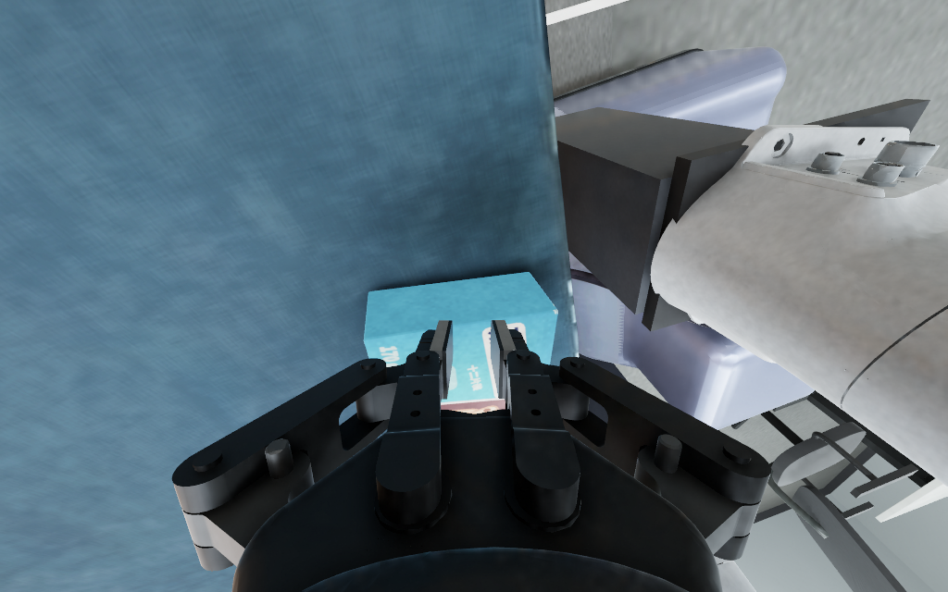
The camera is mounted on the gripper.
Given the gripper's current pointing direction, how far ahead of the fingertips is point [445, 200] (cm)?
Point [445, 200]: 8.1 centimeters.
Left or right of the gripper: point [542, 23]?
Right, I think.
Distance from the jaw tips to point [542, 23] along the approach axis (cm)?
It's 6.2 centimeters.
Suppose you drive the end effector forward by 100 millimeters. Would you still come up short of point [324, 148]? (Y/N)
N
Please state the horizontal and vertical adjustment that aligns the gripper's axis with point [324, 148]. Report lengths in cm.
Move 8.4 centimeters to the left and 9.7 centimeters up.
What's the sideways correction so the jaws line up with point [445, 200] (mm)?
17 millimeters to the left, roughly.
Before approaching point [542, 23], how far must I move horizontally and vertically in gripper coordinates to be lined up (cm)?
The sideways and vertical offset from the gripper's axis to point [542, 23] is 3.9 centimeters to the right and 16.0 centimeters up.
